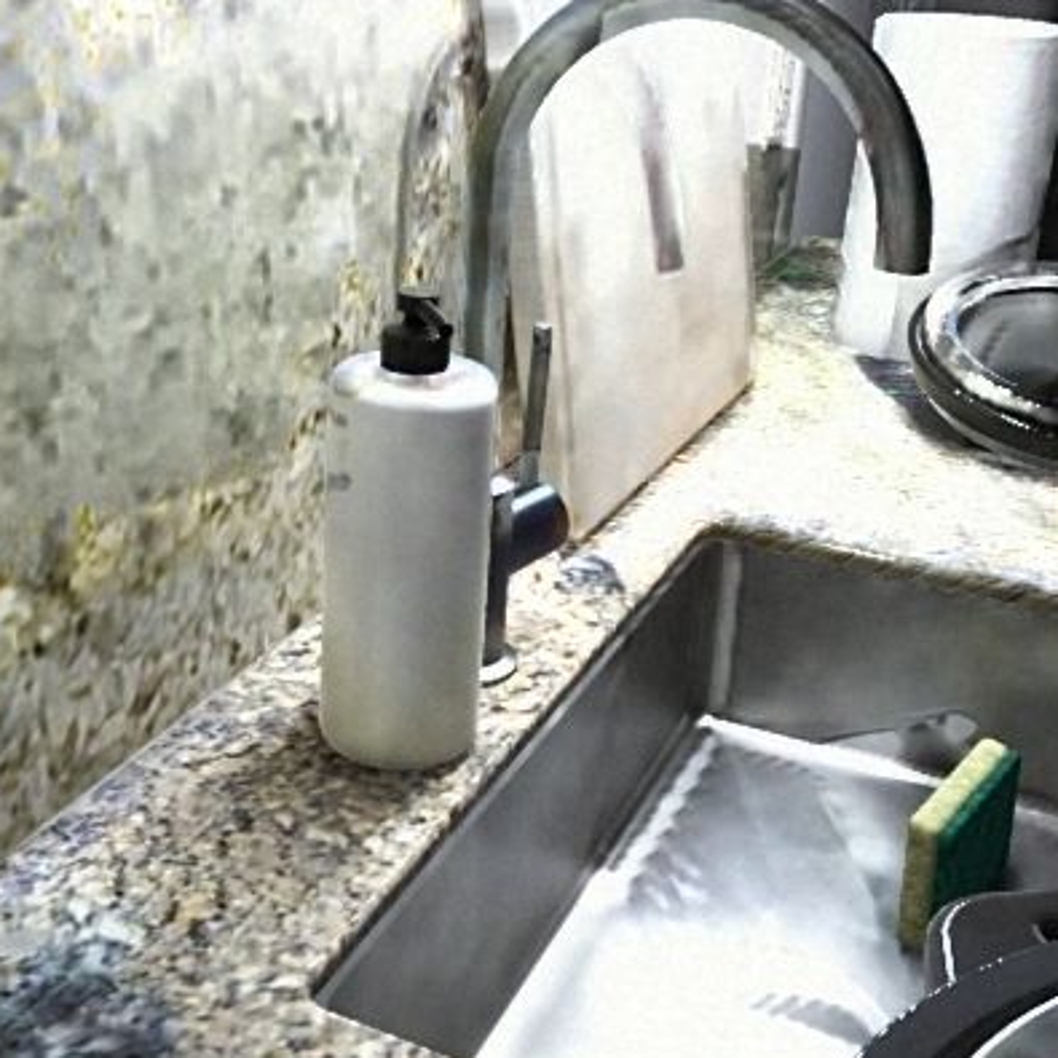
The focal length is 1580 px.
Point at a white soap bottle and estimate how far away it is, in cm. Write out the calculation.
Position in the image: (387, 625)
Edges: (401, 768), (416, 286)
Size in the image = √((416 − 401)² + (768 − 286)²) = 482 px
Physical size ≈ 21.3 cm
Depth = focal length × physical size ÷ size in the image = 1580 × 21.3 ÷ 482 = 69.8 cm
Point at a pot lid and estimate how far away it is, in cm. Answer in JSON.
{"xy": [984, 354], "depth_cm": 117.5}
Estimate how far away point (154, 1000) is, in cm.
55.6
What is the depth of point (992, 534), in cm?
99.5
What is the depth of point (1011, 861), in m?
0.895
